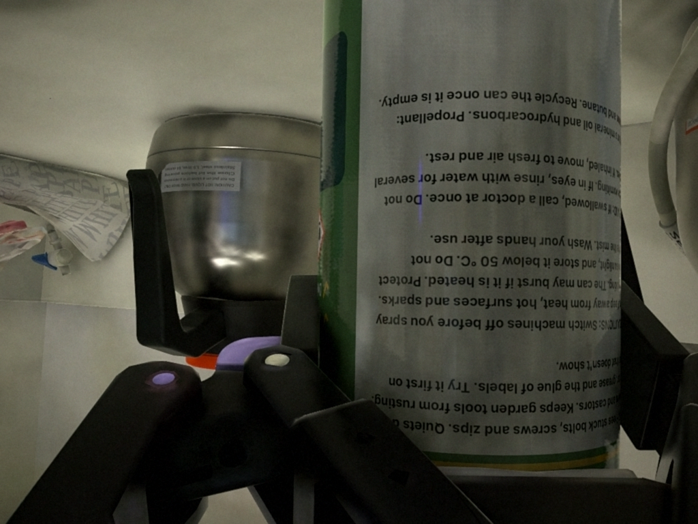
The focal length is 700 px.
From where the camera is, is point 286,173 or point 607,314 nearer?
point 607,314

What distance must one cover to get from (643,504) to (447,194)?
58 mm

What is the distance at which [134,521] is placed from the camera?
0.096 metres

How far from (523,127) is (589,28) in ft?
0.081

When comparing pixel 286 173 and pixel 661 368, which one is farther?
pixel 286 173

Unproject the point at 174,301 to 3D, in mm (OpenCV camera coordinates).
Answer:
(-113, 26, 457)

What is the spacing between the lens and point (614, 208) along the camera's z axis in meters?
0.137

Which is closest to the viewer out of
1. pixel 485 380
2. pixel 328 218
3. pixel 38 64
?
pixel 485 380

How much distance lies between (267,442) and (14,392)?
0.989 metres

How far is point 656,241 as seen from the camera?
46.4 centimetres

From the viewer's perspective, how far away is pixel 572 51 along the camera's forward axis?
12.8 cm

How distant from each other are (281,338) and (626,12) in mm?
247

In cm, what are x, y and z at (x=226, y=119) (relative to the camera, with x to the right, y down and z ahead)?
(-8.6, -10.0, 49.2)

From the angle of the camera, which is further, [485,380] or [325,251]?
[325,251]

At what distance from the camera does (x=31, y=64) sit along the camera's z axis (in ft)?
1.362

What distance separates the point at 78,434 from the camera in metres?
0.100

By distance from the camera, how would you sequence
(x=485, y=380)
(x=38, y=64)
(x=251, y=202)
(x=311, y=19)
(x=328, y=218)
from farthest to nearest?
1. (x=251, y=202)
2. (x=38, y=64)
3. (x=311, y=19)
4. (x=328, y=218)
5. (x=485, y=380)

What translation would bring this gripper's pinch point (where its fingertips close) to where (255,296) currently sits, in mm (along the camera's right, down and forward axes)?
(-93, 15, 337)

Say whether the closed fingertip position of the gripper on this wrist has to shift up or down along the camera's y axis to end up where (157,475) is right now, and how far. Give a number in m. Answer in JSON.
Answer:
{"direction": "down", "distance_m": 0.026}

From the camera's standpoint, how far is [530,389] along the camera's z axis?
0.403 feet

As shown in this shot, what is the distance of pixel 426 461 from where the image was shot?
90mm

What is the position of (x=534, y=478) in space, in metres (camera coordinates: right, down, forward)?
(0.026, 0.030, 0.099)

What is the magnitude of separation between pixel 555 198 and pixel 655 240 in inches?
14.83

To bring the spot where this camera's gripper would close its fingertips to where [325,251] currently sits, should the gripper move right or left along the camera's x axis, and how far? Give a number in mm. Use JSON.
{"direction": "left", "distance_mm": 30}

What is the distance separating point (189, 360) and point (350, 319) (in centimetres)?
42.0

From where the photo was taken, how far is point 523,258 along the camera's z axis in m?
0.124

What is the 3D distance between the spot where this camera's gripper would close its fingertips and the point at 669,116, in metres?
0.185
